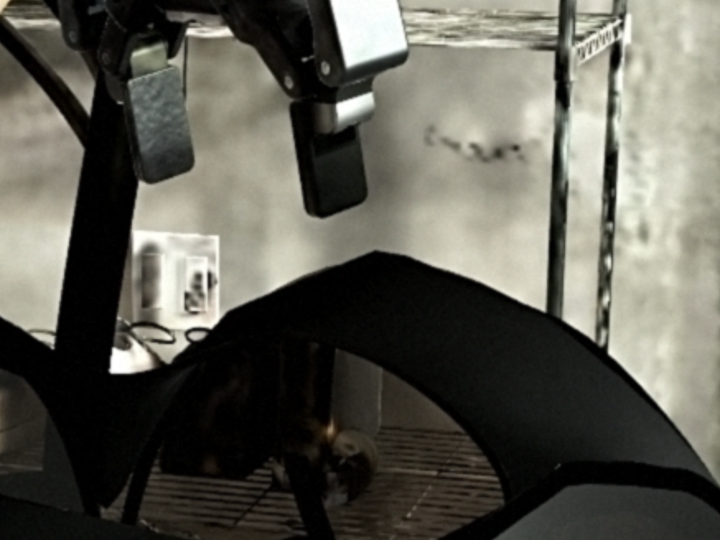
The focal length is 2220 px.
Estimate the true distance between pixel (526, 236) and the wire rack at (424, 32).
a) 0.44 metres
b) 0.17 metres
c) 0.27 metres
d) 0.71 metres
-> a)
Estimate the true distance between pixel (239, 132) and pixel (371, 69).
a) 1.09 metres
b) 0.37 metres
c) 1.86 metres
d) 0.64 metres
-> c)
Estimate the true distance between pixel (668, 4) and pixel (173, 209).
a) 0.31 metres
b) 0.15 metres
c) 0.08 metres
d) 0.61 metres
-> d)
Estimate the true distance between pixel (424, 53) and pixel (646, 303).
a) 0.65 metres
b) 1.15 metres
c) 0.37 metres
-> c)
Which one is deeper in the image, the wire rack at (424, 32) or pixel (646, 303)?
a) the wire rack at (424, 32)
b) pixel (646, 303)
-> b)
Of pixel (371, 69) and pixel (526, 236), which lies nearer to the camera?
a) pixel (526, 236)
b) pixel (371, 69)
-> b)
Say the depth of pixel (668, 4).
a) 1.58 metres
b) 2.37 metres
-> b)
